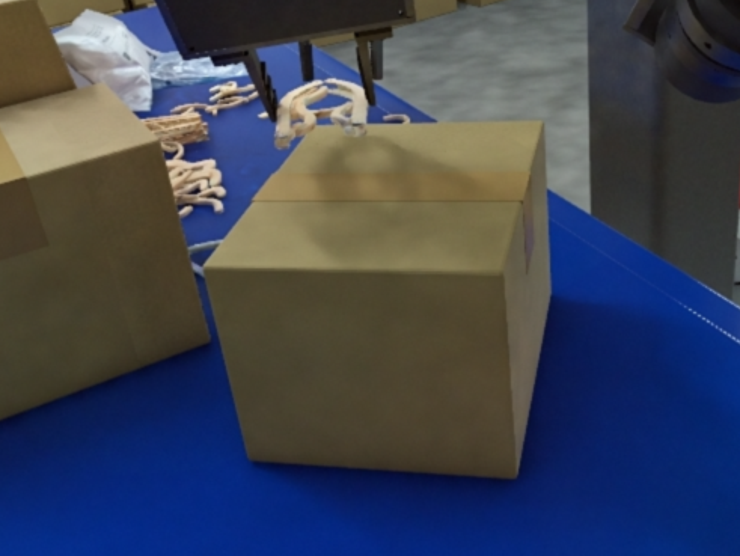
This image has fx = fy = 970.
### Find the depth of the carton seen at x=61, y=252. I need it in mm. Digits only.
788

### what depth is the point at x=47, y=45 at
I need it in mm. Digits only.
907

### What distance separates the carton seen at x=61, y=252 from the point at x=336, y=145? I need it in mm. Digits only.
239

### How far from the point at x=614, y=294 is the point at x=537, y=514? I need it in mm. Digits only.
285

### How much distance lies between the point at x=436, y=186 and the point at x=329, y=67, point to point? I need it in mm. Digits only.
893

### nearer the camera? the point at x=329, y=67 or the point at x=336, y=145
point at x=336, y=145

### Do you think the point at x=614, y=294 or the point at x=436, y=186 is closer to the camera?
point at x=436, y=186

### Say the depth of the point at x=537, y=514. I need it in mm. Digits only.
648

